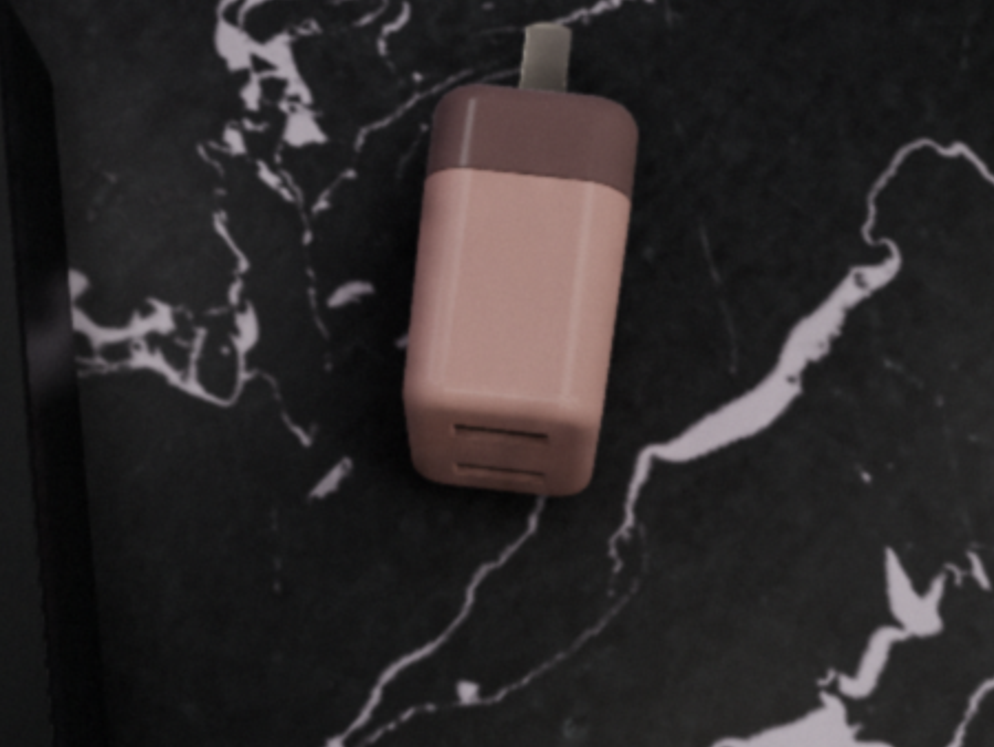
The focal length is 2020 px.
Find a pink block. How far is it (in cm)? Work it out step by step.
Pixel: (491, 193)
Edge pixels: (494, 490), (546, 22)
Size in pixels = √((546 − 494)² + (490 − 22)²) = 471 px
Actual size ≈ 6.5 cm
Distance = focal length × actual size ÷ size in pixels = 2020 × 6.5 ÷ 471 = 27.9 cm
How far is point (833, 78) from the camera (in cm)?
30.8
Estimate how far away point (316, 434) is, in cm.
29.4
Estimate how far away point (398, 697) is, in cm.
28.4
